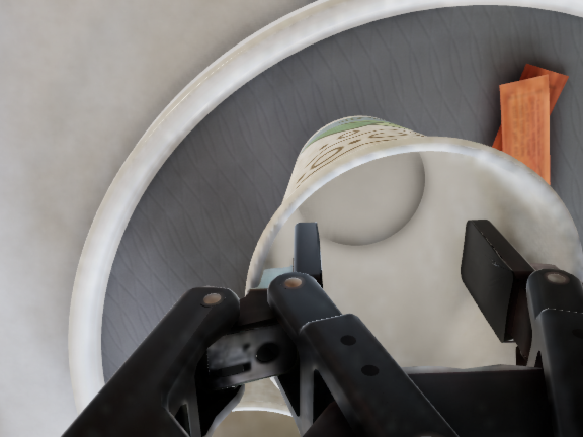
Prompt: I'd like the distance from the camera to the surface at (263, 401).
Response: Seen from the camera, the surface at (263, 401) lies at a depth of 0.201 m.

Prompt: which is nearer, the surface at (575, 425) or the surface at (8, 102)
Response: Of the surface at (575, 425) and the surface at (8, 102), the one in front from the camera's view is the surface at (575, 425).

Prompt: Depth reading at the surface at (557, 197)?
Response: The image puts the surface at (557, 197) at a depth of 0.125 m.

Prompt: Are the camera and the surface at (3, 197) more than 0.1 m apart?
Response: Yes

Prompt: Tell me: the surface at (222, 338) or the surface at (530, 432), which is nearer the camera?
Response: Between the surface at (222, 338) and the surface at (530, 432), the one that comes first in depth is the surface at (530, 432).

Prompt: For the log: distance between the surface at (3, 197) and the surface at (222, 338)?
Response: Going straight from the surface at (3, 197) to the surface at (222, 338) covers 0.246 m.

